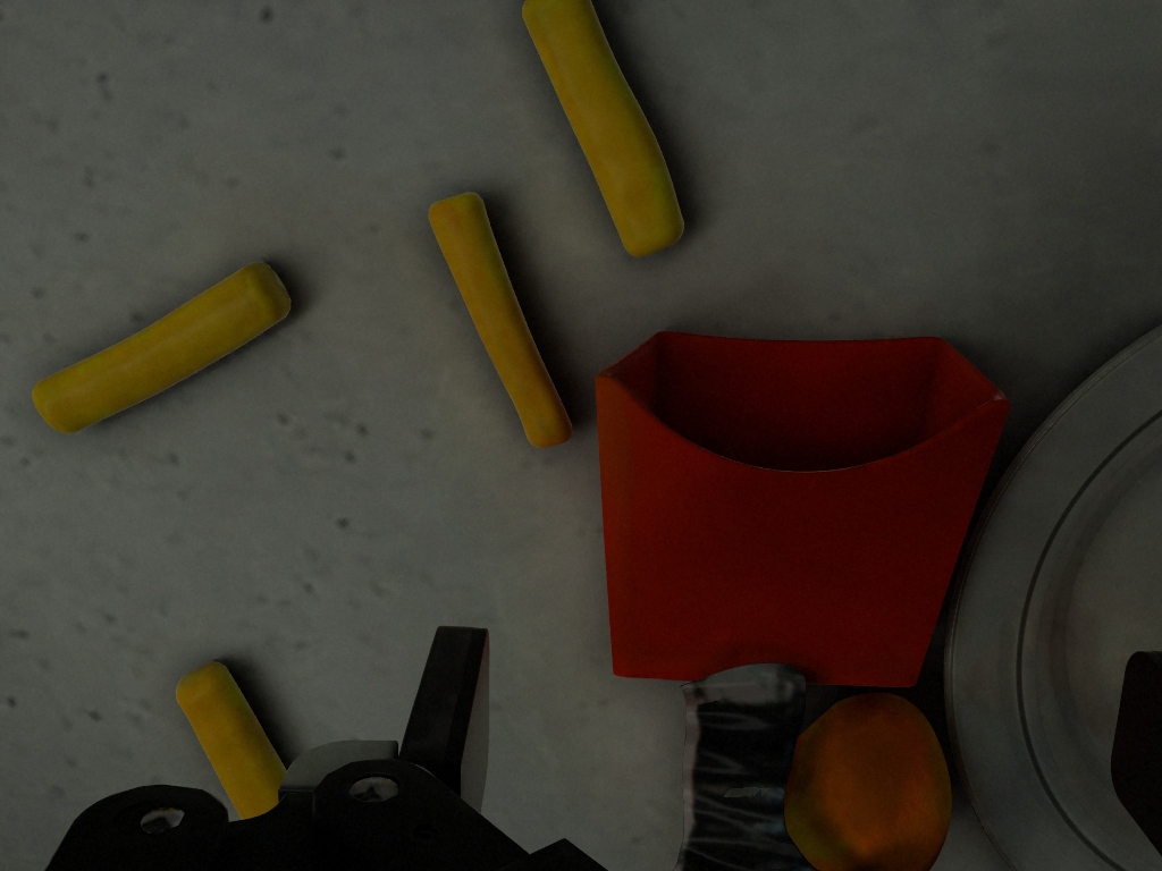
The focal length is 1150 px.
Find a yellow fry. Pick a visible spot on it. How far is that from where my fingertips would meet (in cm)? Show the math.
Where the fingertips would meet: pixel (788, 653), depth: about 16.8 cm
Yellow fry: pixel (93, 387), depth: about 22.8 cm
Ahead = object depth - fingertip depth = 22.8 - 16.8 = 6.0 cm
Right of the fingertips: about -12.7 cm
Down from the fingertips: about -4.1 cm
Straight-line distance = sqrt(ahead^2 + right^2 + down^2) = sqrt(6.0^2 + (-12.7)^2 + (-4.1)^2) = 14.6 cm
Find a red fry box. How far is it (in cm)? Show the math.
Location: (855, 488)
Edge pixels: (602, 506), (973, 512)
Span in pixels = sqrt((973 - 602)^2 + (512 - 506)^2) = 371 px
True span: about 6.7 cm
Depth = focal length * true span / span in pixels = 1150 * 6.7 / 371 = 20.8 cm
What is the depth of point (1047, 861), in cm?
24.7
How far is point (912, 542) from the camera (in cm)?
21.1
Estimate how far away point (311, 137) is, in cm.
22.7
